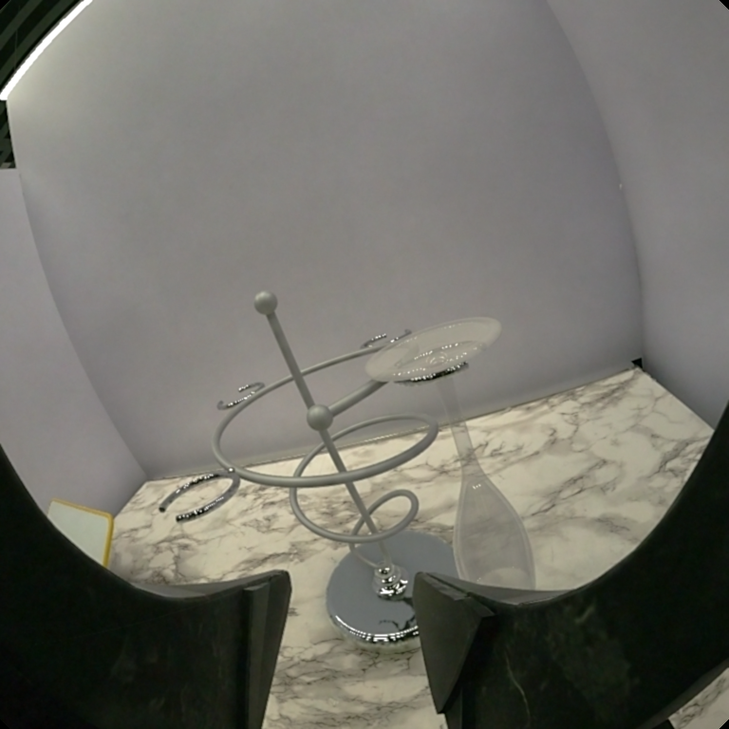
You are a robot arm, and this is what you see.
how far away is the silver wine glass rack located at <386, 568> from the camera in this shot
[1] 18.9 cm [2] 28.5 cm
2
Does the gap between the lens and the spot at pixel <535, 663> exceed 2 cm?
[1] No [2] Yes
2
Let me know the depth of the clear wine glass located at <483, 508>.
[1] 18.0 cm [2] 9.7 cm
1
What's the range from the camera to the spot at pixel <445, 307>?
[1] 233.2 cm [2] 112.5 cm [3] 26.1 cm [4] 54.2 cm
4
